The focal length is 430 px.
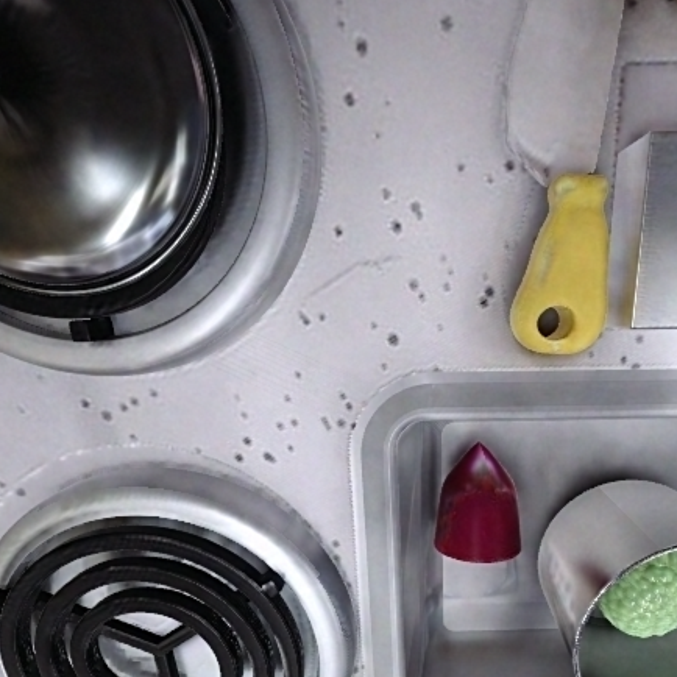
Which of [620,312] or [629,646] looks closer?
[620,312]

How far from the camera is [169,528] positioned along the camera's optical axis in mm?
144

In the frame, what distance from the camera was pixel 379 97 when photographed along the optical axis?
0.14 metres

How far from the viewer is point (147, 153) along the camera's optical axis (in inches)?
4.77

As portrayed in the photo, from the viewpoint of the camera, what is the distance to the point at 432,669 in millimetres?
193

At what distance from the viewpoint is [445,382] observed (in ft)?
0.45

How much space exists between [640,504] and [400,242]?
147mm

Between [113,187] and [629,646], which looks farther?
[629,646]

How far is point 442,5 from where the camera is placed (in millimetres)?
130

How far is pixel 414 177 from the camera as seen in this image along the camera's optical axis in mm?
134

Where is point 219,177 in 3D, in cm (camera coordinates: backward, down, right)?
(-13.0, -3.9, -2.7)

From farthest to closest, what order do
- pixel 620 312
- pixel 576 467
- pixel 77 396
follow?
1. pixel 576 467
2. pixel 77 396
3. pixel 620 312

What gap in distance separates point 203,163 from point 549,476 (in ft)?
0.61

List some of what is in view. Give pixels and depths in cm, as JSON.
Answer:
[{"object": "knife", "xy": [540, 119], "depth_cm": 12.3}]

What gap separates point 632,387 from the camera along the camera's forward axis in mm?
124

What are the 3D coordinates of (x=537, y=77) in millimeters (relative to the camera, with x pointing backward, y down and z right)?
(-124, -69, 56)

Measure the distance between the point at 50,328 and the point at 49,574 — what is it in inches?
3.04

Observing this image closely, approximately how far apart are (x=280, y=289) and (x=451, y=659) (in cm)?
20.7
